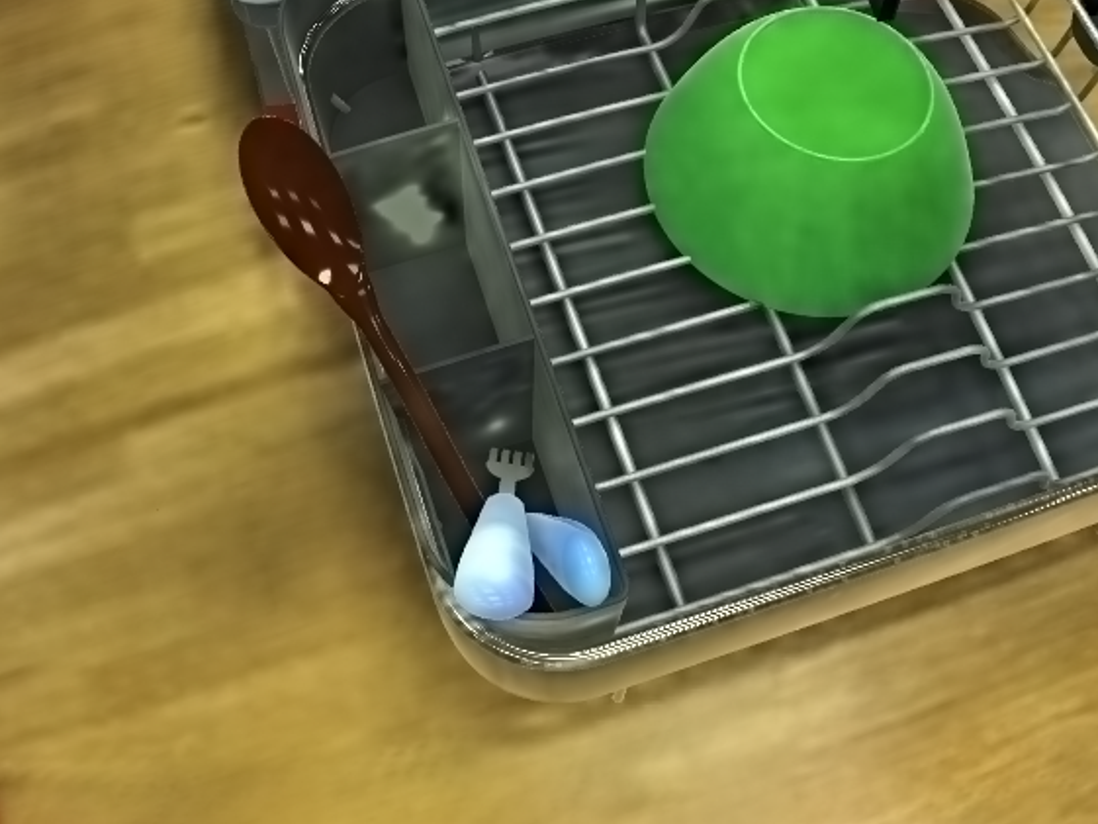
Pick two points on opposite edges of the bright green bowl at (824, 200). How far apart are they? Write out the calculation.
Physical size ~ 14.1 cm
Edges: (658, 221), (957, 111)
Size in the image = sqrt((957 - 658)**2 + (221 - 111)**2) = 319 px
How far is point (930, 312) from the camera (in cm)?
57.0
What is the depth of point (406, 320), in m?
0.514
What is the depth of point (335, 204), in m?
0.384
